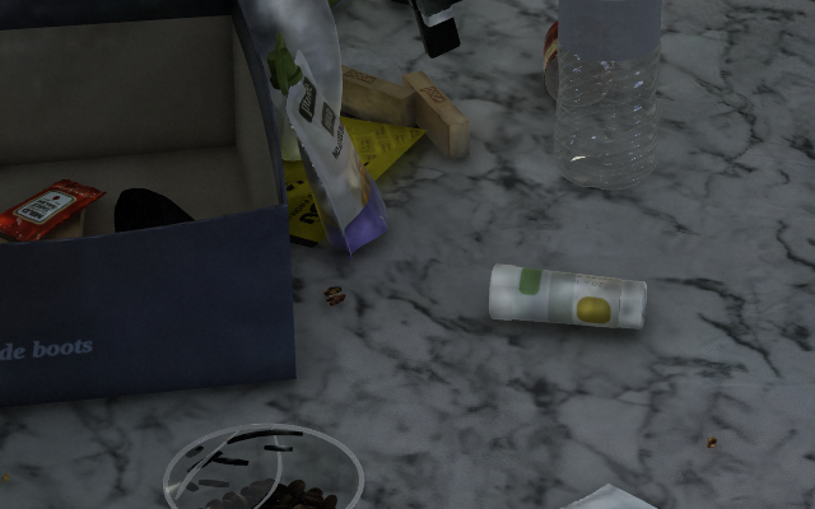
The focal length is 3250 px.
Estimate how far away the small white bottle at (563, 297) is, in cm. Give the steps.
Physical span ≈ 7.5 cm
Endpoints: (489, 290), (618, 303)
Span in pixels = √((618 - 489)² + (303 - 290)²) = 130 px
Depth = focal length × physical span / span in pixels = 3250 × 7.5 / 130 = 187.5 cm
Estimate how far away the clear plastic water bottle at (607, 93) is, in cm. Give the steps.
Physical span ≈ 6.1 cm
Endpoints: (557, 92), (655, 95)
Span in pixels = √((655 - 557)² + (95 - 92)²) = 98 px
Depth = focal length × physical span / span in pixels = 3250 × 6.1 / 98 = 202.3 cm
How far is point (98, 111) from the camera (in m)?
2.04
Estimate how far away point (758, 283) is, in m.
1.94
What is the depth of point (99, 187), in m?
2.03
